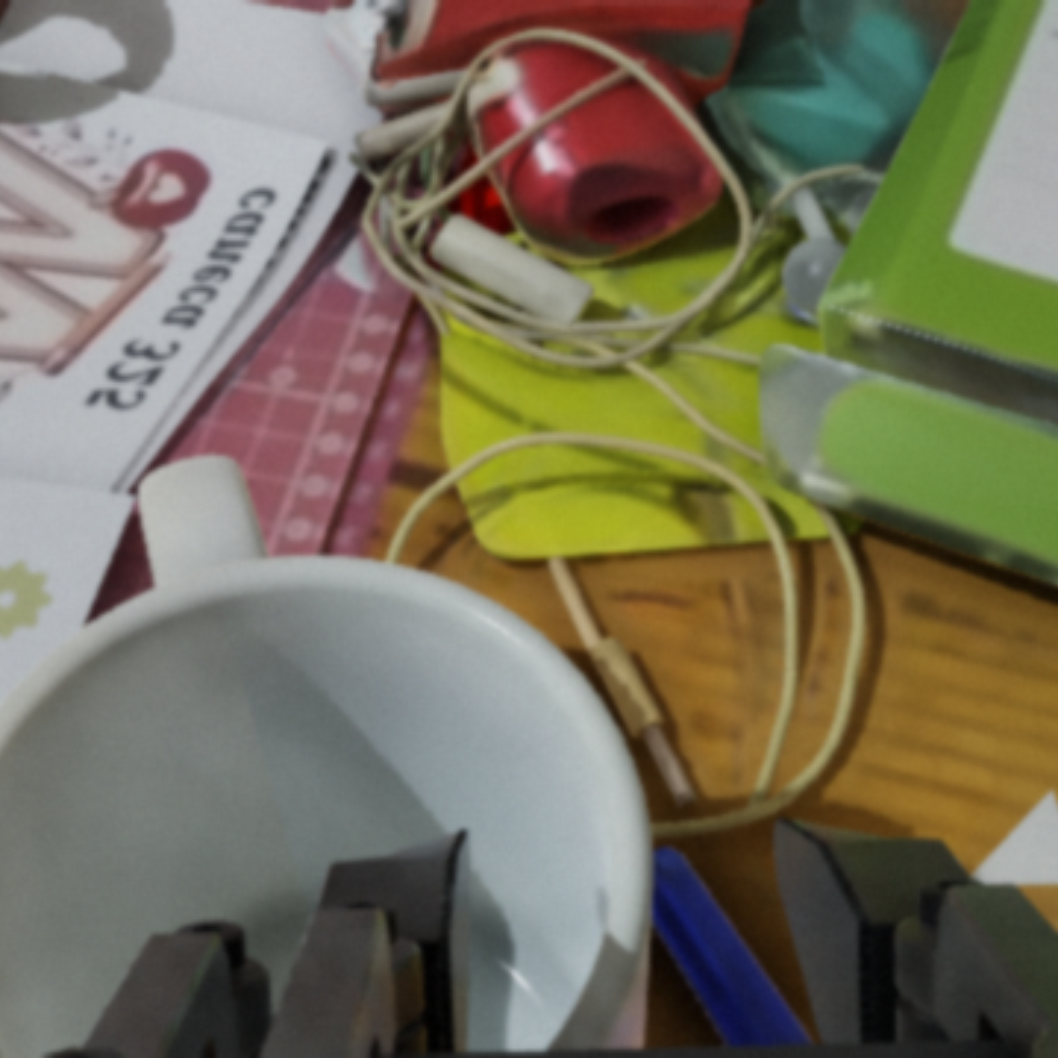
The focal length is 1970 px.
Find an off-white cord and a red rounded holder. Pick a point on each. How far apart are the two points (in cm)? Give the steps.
Off-white cord: at (454, 245), depth ≈ 38.5 cm
Red rounded holder: at (586, 177), depth ≈ 38.0 cm
Difference in the image plane ≈ 2.9 cm
Depth difference = 38.5 - 38.0 = 0.5 cm
Total distance = sqrt(difference in the image plane^2 + depth difference^2) = sqrt(2.9^2 + 0.5^2) = 2.9 cm
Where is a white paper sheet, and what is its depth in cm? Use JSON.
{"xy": [236, 42], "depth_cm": 42.4}
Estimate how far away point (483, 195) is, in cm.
41.7
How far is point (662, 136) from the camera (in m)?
0.382
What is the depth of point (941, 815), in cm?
33.1
